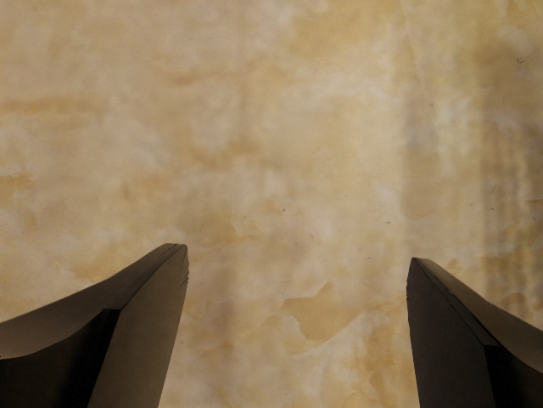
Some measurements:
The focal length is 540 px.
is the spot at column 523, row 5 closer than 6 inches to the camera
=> no
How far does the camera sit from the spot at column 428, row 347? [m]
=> 0.121 metres
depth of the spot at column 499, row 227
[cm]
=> 30.6 centimetres
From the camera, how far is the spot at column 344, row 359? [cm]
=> 28.9 centimetres
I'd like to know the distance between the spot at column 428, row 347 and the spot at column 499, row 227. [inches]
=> 8.2 inches
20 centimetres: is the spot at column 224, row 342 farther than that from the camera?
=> yes
